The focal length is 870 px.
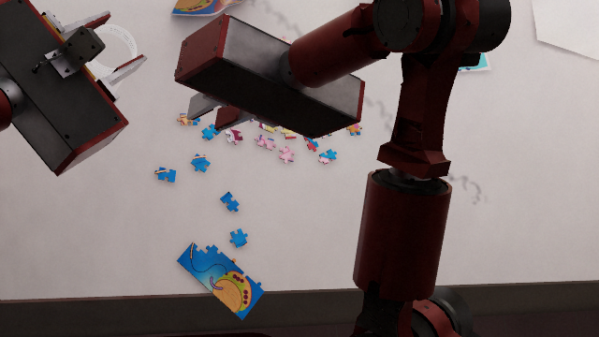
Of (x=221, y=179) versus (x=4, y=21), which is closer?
(x=4, y=21)

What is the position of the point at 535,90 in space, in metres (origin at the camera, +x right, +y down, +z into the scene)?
(0.355, -0.117, 1.312)

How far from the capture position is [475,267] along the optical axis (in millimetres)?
1160

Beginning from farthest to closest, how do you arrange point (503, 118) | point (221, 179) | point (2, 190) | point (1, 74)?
point (503, 118)
point (221, 179)
point (2, 190)
point (1, 74)

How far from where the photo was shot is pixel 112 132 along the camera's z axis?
80.4 centimetres

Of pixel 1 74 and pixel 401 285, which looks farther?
pixel 1 74

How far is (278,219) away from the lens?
1052mm

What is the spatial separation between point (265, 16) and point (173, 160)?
246mm

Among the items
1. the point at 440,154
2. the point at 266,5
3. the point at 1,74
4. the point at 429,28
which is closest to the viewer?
the point at 429,28

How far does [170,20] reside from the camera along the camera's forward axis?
1.073 metres

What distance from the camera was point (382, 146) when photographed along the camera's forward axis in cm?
73.9

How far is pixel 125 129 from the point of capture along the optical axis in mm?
1002

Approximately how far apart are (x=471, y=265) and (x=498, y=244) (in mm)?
58

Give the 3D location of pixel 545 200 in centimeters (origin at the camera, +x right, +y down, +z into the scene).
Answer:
(35.2, 4.6, 125.0)

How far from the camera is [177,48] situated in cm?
106.5

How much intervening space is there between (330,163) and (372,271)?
1.299 feet

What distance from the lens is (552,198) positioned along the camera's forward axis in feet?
4.127

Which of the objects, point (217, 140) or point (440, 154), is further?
point (217, 140)

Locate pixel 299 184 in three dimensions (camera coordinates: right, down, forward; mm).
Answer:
(1, 20, 1081)

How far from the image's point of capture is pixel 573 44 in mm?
1373

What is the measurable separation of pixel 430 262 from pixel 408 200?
2.41 inches

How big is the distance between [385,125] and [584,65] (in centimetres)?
40.9

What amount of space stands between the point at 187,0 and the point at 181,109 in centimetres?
13.1
